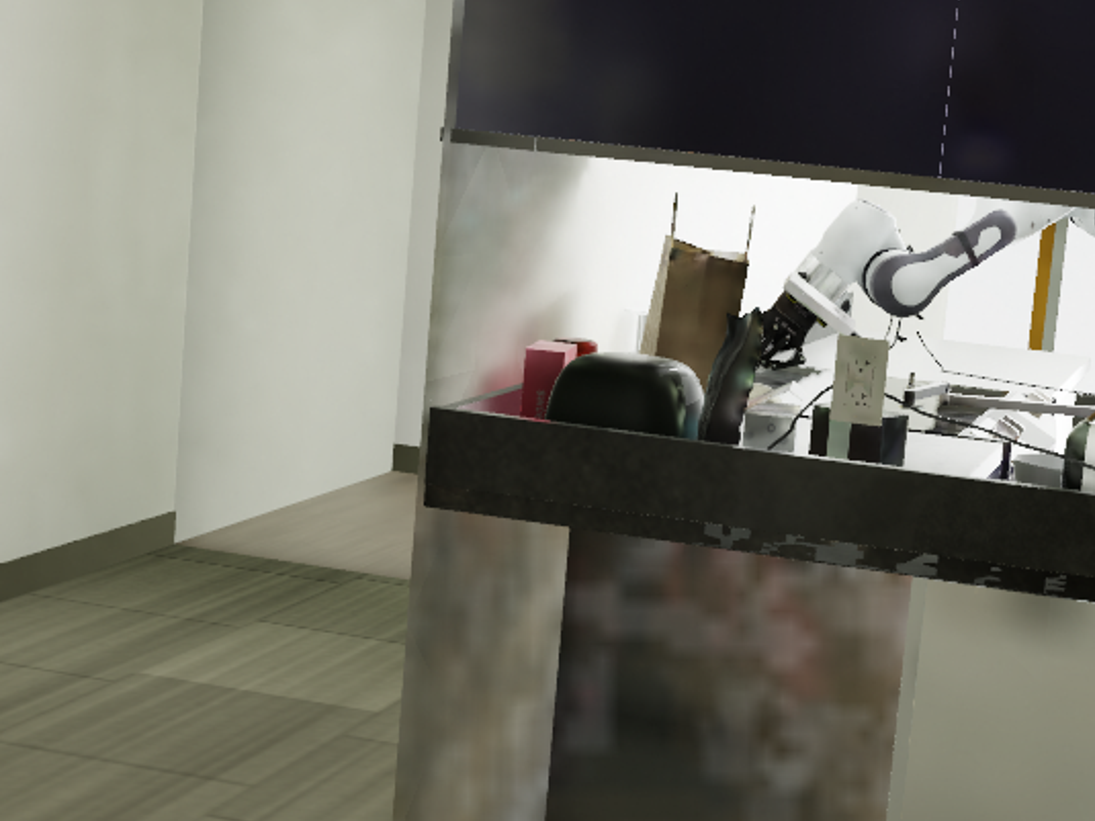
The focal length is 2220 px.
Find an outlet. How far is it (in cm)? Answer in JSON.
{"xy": [864, 365], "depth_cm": 286.8}
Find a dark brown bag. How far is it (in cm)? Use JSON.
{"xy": [729, 385], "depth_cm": 298.6}
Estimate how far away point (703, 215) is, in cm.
430.9
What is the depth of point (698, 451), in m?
2.932
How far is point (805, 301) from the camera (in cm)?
351.2
